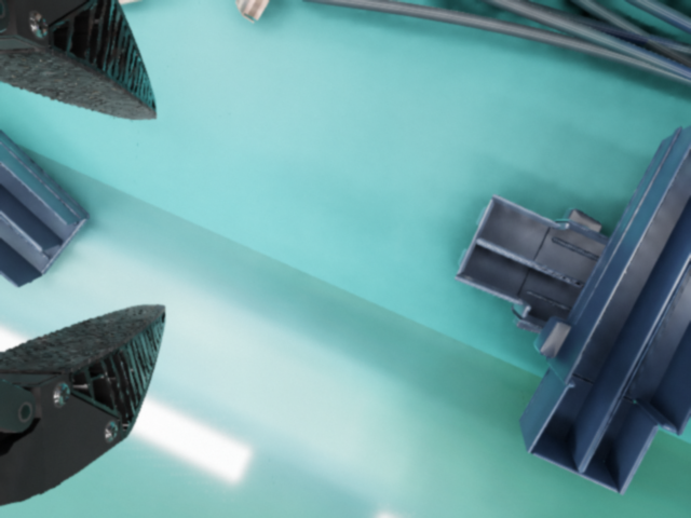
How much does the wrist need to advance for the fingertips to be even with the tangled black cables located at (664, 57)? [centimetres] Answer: approximately 5.5 centimetres
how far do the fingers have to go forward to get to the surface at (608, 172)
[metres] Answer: approximately 0.072 metres
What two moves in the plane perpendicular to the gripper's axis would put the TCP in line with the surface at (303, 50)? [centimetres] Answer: right 3.9 centimetres; up 7.4 centimetres
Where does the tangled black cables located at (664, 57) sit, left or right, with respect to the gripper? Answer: right
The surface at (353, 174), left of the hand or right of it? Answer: right
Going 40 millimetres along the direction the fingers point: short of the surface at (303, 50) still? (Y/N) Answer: Y
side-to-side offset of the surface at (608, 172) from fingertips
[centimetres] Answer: right 17.5 centimetres
